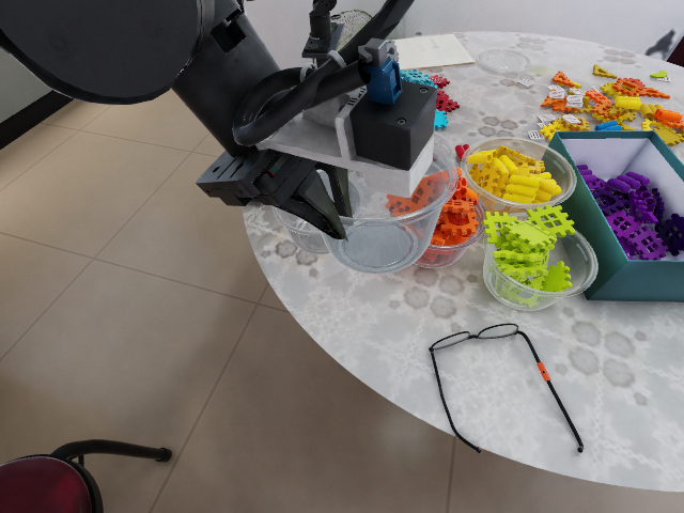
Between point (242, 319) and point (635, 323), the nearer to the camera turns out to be point (635, 323).
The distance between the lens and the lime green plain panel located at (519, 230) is 0.5 m.
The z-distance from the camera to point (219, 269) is 1.5 m.
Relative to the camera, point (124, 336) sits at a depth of 1.3 m.
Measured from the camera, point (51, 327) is 1.3 m away.
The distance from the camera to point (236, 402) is 1.2 m.
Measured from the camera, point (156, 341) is 1.3 m away.
